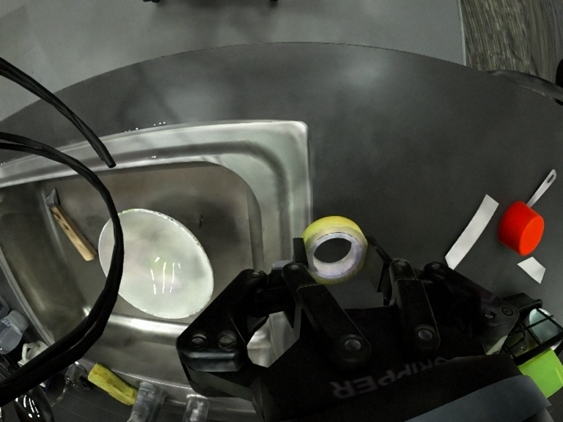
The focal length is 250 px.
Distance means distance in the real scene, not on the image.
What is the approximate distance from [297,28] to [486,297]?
3.550 feet

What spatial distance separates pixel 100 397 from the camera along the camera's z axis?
38.4 centimetres

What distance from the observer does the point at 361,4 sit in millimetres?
777

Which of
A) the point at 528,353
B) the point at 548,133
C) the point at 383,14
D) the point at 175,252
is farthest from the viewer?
the point at 383,14

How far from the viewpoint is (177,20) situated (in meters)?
0.804

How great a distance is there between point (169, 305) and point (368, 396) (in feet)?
1.243

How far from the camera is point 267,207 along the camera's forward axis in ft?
0.667

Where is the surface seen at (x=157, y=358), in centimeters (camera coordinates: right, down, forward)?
(-23.5, 28.0, 38.1)

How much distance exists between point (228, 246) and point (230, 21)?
37.67 inches

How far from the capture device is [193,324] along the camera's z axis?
0.078 m

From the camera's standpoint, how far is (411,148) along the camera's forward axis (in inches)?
7.28

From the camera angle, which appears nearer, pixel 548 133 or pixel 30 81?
pixel 30 81

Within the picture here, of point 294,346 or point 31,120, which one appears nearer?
point 294,346

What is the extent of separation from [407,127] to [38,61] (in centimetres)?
183.7

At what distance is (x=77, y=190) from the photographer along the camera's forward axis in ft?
1.092

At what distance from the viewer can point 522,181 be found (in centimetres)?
19.1

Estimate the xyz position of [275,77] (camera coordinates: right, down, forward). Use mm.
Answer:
(-5, -98, 167)
